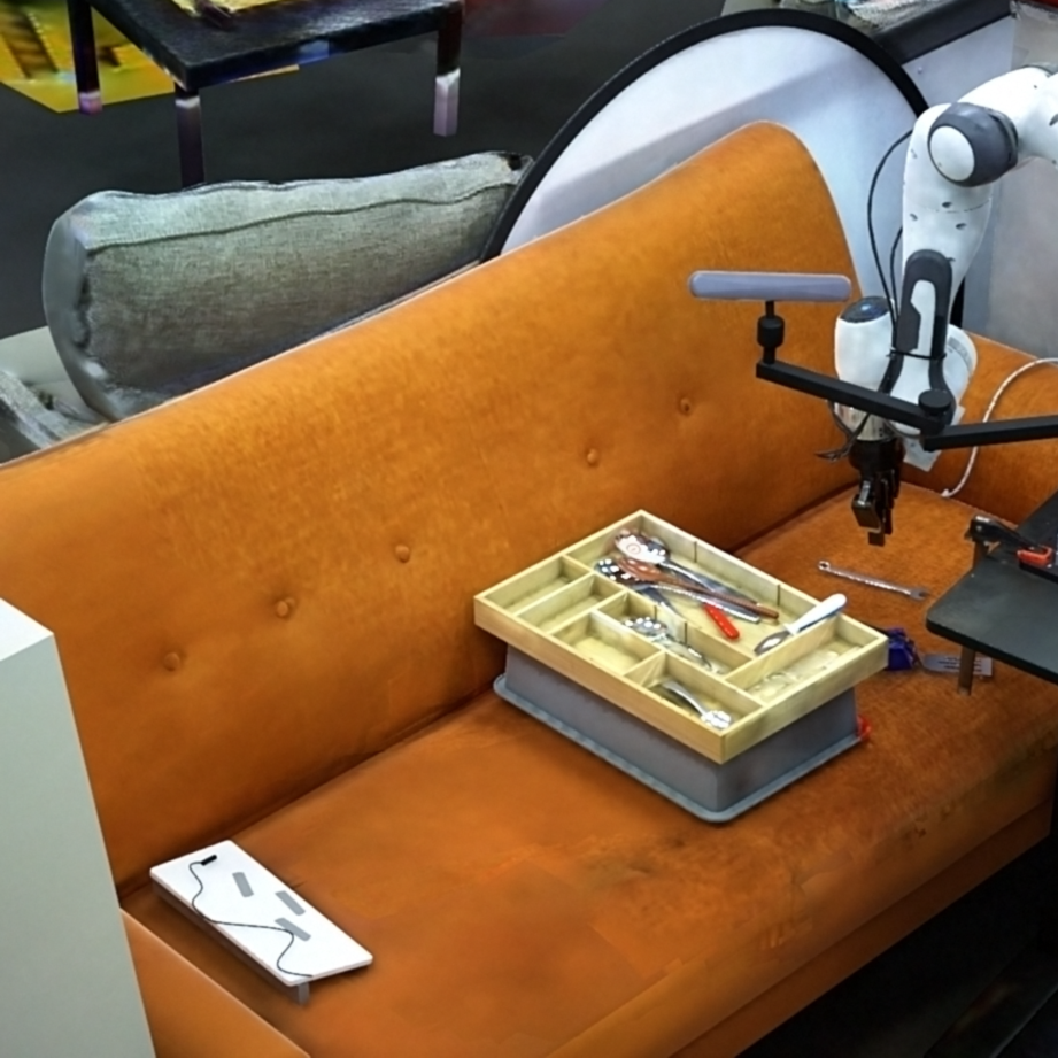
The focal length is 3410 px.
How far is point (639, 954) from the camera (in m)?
4.033
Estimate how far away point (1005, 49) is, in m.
5.359
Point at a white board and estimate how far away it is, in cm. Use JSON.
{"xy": [269, 934], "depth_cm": 399.3}
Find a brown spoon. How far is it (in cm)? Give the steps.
Pixel: (633, 565)
Opposite edges: (617, 561), (778, 615)
Size in pixels = sqrt((778 - 617)^2 + (615 - 561)^2) = 170 px
True size: about 23.2 cm
Depth = focal length * true size / size in pixels = 3410 * 23.2 / 170 = 465.4 cm
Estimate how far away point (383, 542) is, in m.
4.328
